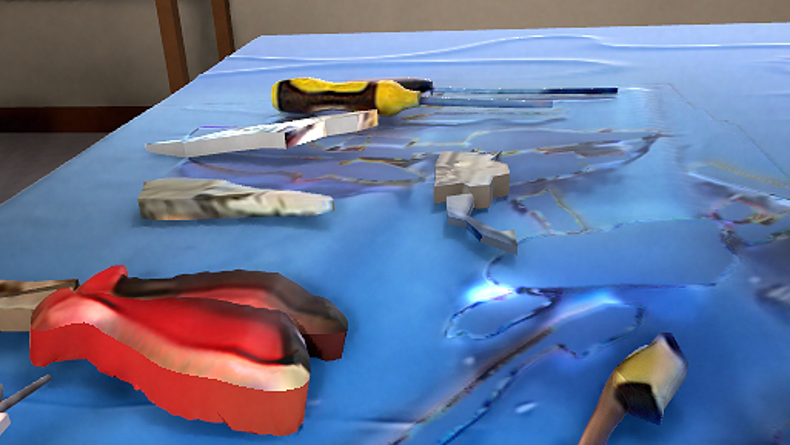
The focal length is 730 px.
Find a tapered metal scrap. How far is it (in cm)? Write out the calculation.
Position in the image: (288, 204)
Edges: (137, 198), (330, 198)
Size in the image = 330 - 137 = 193 px
True size ≈ 10.1 cm
Distance = focal length · true size / size in the image = 730 · 10.1 / 193 = 38.2 cm
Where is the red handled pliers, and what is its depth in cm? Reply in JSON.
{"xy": [205, 371], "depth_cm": 22.4}
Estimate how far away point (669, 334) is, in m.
0.224
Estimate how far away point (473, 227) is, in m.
0.326
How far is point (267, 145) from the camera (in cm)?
45.9
